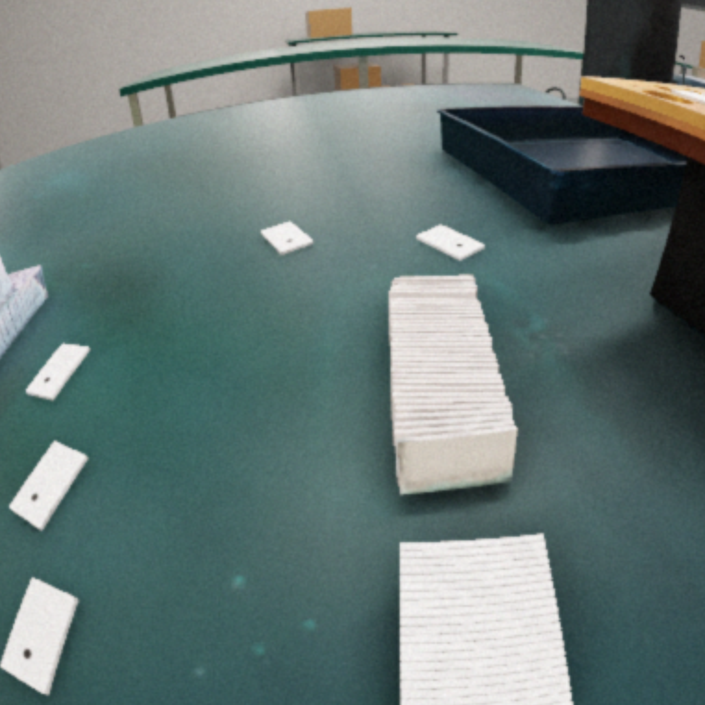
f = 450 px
Q1. quick q: the spot at [67, 371] under 360 mm from the cam? Write 1 for yes and 0 for no.
A1. 1

Q2. Could you estimate how far the spot at [319, 550] is from the camera, in mm?
A2. approx. 123 mm

Q3. how far away is the spot at [620, 108] from the camera in this shot
Report lengths in mm.
A3. approx. 122 mm

Q4. What depth does the camera see the spot at [531, 618] at, in mm?
A4. approx. 82 mm

